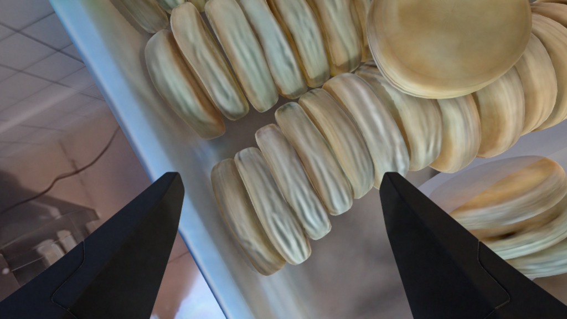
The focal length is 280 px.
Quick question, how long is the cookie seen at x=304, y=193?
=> 9.6 cm
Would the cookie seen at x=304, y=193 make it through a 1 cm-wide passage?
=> no
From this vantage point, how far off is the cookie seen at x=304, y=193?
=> 19.5 cm
